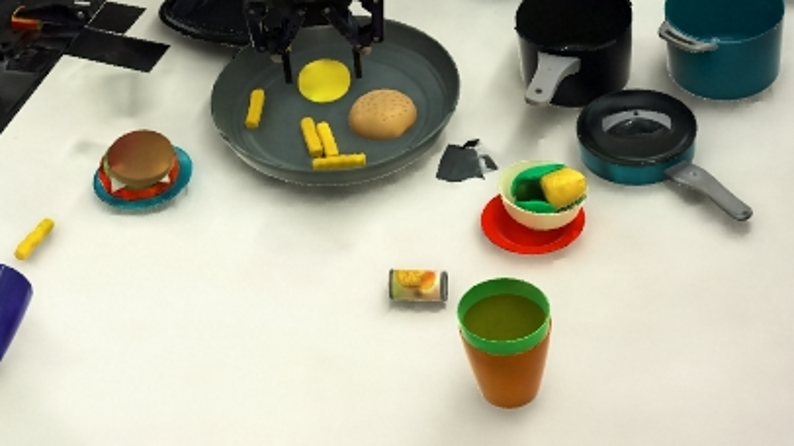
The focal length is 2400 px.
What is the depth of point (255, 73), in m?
2.492
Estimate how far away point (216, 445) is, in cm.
210.1
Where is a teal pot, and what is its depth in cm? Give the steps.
Pixel: (742, 12)
Opposite edges: (661, 27), (781, 36)
Size in pixels = sqrt((781 - 661)^2 + (36 - 27)^2) = 120 px
Actual size: about 11.4 cm
Depth = focal length * actual size / size in pixels = 2400 * 11.4 / 120 = 228.0 cm
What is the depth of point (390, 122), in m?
2.378
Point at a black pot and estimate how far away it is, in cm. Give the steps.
Pixel: (583, 67)
Opposite edges: (518, 41), (631, 41)
Size in pixels = 631 - 518 = 113 px
Actual size: about 10.9 cm
Depth = focal length * actual size / size in pixels = 2400 * 10.9 / 113 = 231.5 cm
